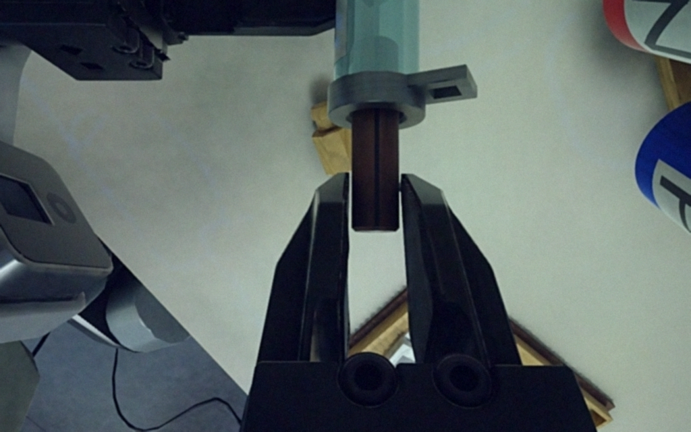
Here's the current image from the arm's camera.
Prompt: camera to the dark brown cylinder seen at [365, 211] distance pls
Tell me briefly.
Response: 11.4cm from the camera.

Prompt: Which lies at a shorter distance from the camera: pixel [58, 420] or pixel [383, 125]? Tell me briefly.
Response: Pixel [383, 125], I think.

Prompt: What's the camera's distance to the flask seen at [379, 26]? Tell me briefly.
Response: Roughly 11.3cm from the viewpoint.

